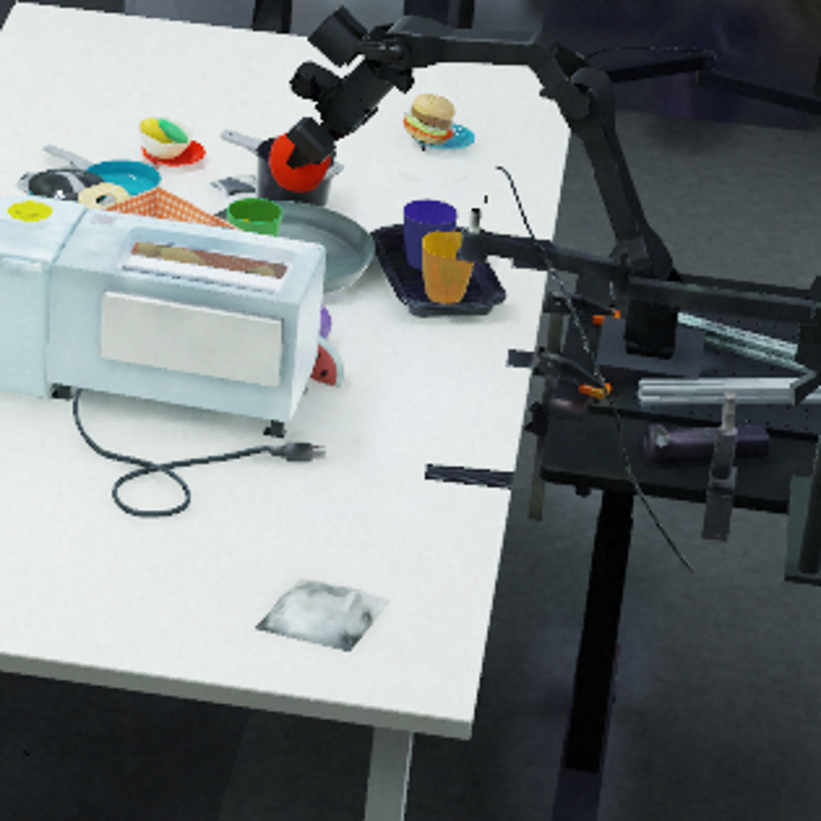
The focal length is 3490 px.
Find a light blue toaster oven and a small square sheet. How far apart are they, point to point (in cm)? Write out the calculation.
Light blue toaster oven: at (201, 342), depth ≈ 441.6 cm
Small square sheet: at (334, 626), depth ≈ 409.2 cm
Difference across the image ≈ 37.7 cm
Depth difference = 441.6 − 409.2 = 32.4 cm
Total distance = √(difference across the image² + depth difference²) = √(37.7² + 32.4²) = 49.7 cm
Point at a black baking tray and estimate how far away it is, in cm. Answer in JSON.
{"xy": [478, 301], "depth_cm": 483.7}
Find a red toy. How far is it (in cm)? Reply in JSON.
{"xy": [280, 157], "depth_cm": 481.1}
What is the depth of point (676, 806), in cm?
517.2
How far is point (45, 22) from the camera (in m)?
5.574
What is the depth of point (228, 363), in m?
4.422
